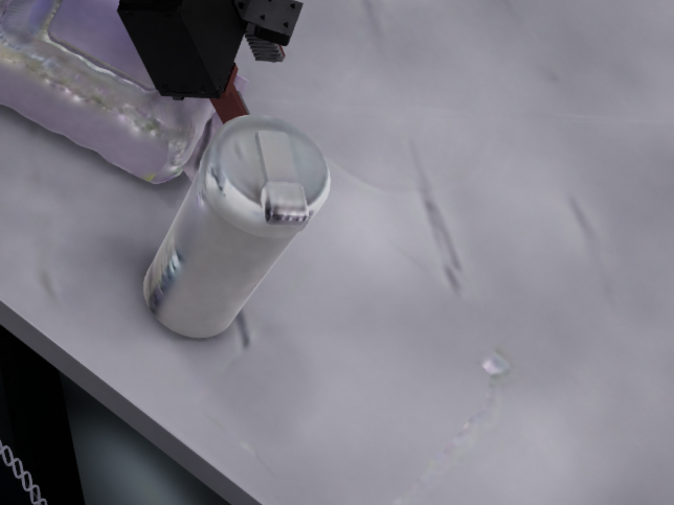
I'm wondering how far the point at 224,52 is from the white drink container at 200,294. Report lengths in m. -> 0.16
Depth reading at the white drink container at 200,294 (m)? -> 2.02
Can you tell if the point at 224,52 is more than 0.9 metres away from the camera? Yes or no? -> yes
What distance separates the point at 181,152 from the camera (m)? -> 2.10
how far away is the point at 277,129 from the camera in this shot
Report lengths in m. -> 1.98
From this vantage point, how far off is the point at 77,112 (m)? -> 2.09
What's the camera depth reading for the point at 219,112 (m)? -> 2.07
Let me know the depth of the point at 130,113. Report lengths in m. -> 2.09
